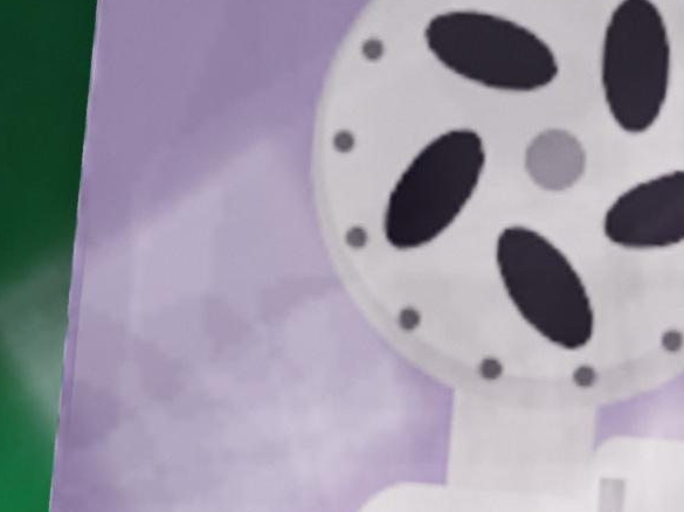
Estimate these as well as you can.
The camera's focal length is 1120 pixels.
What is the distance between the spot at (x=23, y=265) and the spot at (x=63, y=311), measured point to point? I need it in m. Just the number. 0.010
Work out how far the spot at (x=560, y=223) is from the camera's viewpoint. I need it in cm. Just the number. 10.9
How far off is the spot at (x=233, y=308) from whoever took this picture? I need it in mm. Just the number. 111
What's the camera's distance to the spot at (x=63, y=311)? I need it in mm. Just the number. 180
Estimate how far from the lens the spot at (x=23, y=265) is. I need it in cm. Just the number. 18.1
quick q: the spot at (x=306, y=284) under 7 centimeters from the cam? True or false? false
